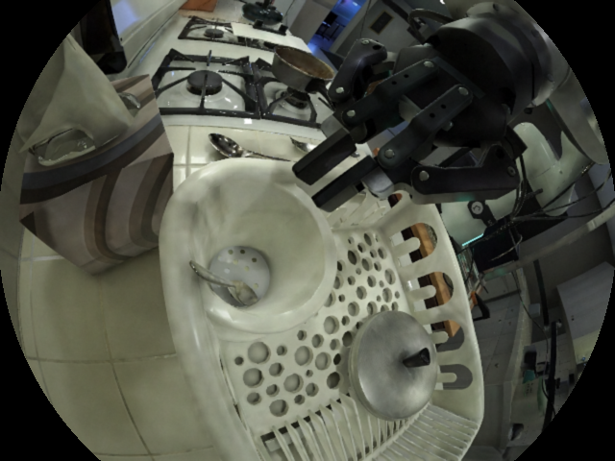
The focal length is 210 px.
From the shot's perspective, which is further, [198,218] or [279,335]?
[279,335]

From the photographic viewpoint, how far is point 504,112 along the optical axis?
6.6 cm

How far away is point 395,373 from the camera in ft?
0.65

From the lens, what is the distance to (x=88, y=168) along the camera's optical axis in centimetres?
7.1

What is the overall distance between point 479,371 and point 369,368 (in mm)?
208

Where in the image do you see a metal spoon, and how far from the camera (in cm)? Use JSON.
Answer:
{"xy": [246, 298], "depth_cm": 19.2}

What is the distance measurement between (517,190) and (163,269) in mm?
339

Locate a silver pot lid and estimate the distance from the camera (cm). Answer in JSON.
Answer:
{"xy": [399, 388], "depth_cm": 18.5}

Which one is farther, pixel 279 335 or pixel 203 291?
pixel 279 335

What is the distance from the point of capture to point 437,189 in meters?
0.08

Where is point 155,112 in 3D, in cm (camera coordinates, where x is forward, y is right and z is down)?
(10.3, -10.3, -8.0)

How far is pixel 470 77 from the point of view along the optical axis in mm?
74

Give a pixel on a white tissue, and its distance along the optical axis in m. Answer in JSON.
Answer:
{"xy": [99, 115], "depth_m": 0.061}

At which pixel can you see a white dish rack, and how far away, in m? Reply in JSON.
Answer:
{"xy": [212, 208], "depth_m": 0.144}

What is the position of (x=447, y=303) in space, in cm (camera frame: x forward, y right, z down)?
(26.0, 21.0, 11.0)

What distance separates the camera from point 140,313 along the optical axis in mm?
153

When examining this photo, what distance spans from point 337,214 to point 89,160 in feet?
0.79

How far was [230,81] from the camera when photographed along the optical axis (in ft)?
1.33

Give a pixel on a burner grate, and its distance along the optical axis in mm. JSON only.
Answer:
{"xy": [258, 86], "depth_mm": 388}

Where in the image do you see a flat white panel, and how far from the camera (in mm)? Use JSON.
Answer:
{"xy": [242, 29], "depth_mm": 466}

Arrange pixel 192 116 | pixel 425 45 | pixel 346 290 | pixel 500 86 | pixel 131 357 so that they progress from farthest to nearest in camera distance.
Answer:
pixel 192 116, pixel 346 290, pixel 131 357, pixel 425 45, pixel 500 86

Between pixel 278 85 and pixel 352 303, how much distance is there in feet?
1.80

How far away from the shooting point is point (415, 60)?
88mm
